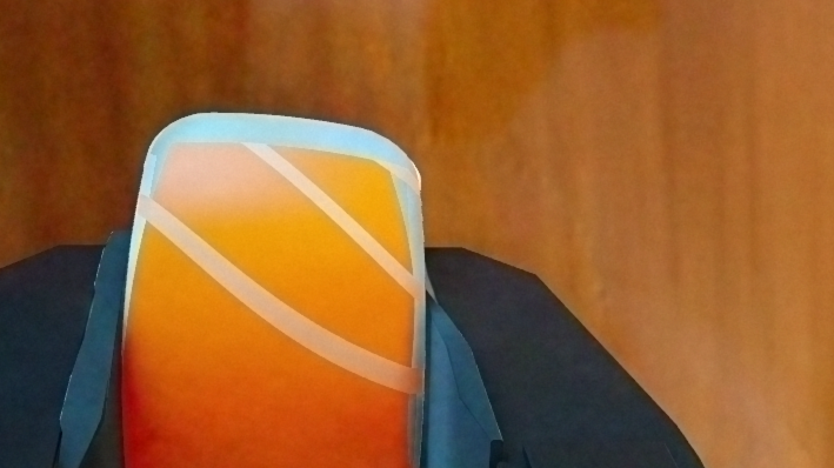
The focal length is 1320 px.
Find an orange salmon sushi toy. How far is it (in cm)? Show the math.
Location: (289, 408)
Edges: (123, 315), (425, 315)
Apparent size = 425 - 123 = 302 px
True size ≈ 2.7 cm
Depth = focal length × true size / apparent size = 1320 × 2.7 / 302 = 11.8 cm
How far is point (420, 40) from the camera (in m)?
0.164
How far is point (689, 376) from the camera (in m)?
0.176
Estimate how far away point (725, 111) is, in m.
0.162
